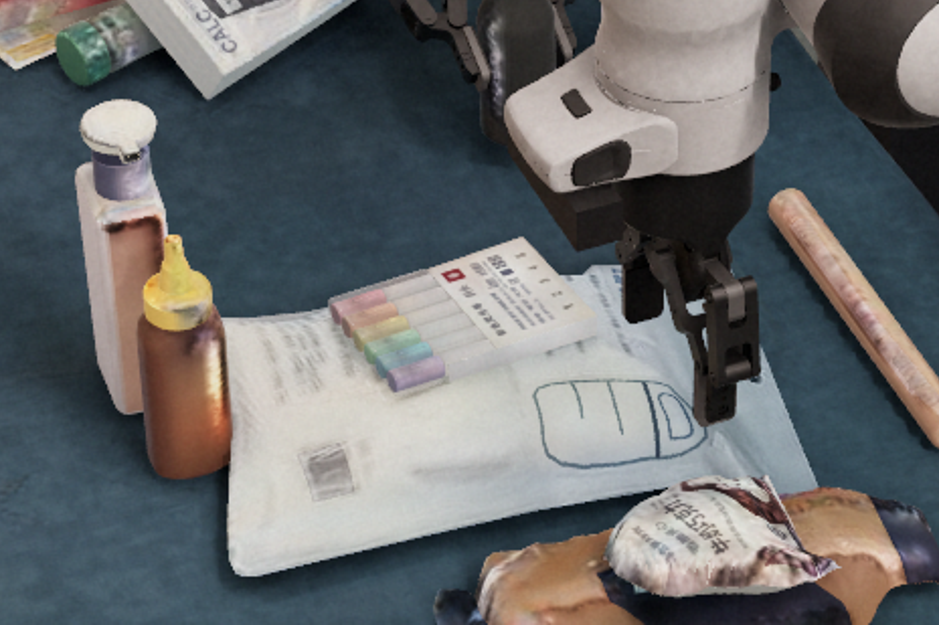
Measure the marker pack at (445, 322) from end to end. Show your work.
True size ~ 13.8 cm
Endpoints: (358, 350), (566, 284)
Apparent size = sqrt((566 - 358)**2 + (350 - 284)**2) = 218 px
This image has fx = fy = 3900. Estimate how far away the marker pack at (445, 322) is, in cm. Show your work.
Depth = focal length * true size / apparent size = 3900 * 13.8 / 218 = 246.9 cm
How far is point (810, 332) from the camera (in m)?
2.38
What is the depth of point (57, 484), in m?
2.30
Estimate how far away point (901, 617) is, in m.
2.18
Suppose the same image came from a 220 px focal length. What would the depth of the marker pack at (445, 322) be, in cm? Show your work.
Depth = focal length * true size / apparent size = 220 * 13.8 / 218 = 13.9 cm
